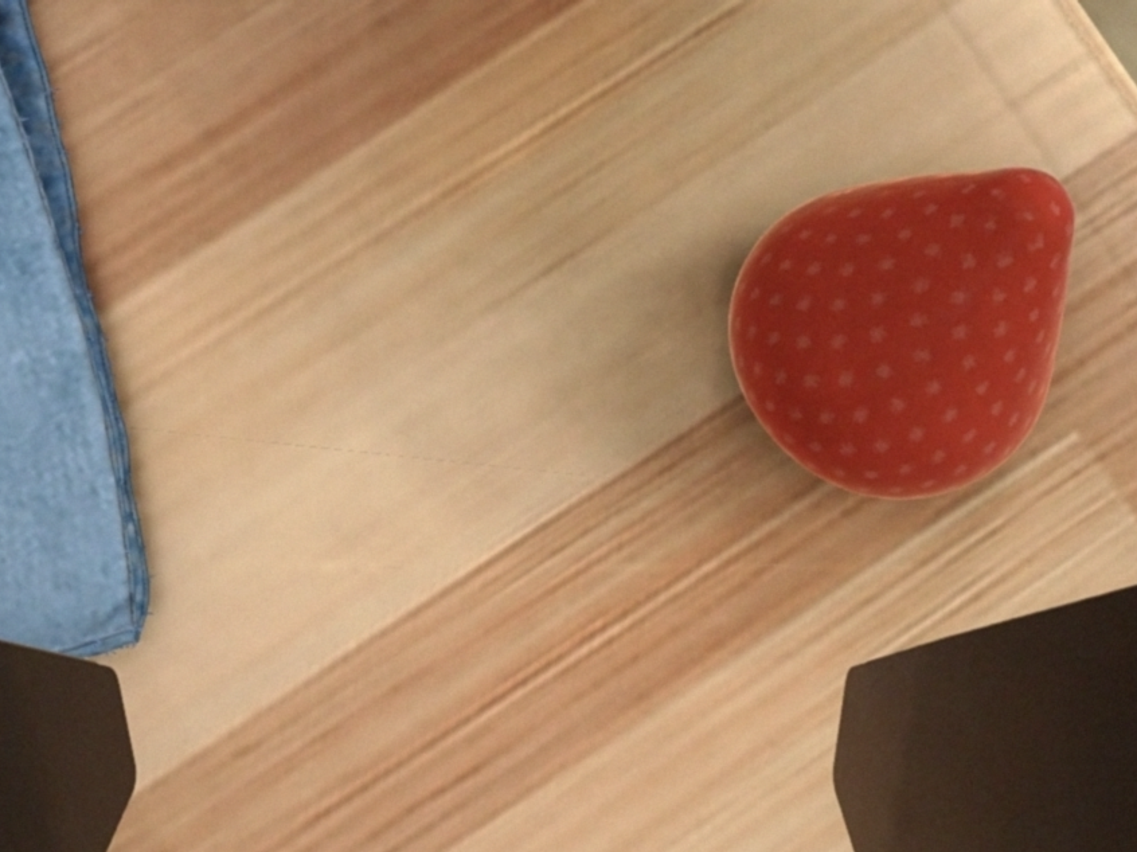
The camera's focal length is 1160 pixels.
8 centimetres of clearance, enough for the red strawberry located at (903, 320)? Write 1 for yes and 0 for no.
1
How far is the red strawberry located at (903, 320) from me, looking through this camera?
130 millimetres
